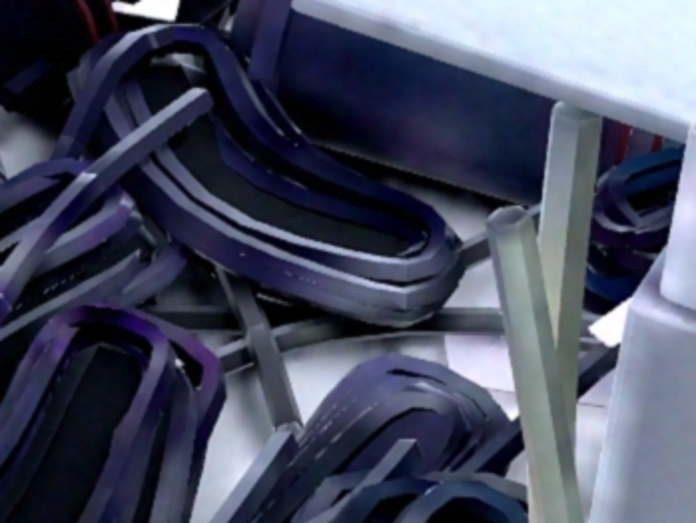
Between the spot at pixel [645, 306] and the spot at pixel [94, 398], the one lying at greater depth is the spot at pixel [94, 398].
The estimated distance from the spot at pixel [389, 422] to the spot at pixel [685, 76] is 26.3 centimeters.
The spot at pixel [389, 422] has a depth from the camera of 70.8 centimeters.
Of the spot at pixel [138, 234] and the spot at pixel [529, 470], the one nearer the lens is the spot at pixel [529, 470].
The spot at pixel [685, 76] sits 45.1 centimeters from the camera.
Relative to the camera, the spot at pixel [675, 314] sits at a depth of 43.7 centimeters.
